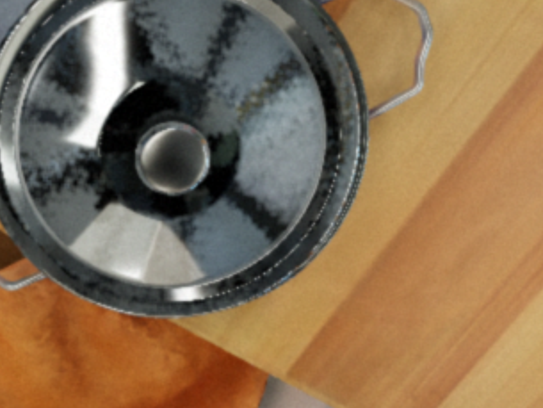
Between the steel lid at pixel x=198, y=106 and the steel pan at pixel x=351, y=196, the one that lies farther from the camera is the steel pan.
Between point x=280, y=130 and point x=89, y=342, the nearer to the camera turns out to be point x=280, y=130.
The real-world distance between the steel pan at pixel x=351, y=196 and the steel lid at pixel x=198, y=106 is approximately 2.0 in.
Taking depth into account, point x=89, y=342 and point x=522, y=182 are 7.0 in apart.
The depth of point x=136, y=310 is 5.5 in.
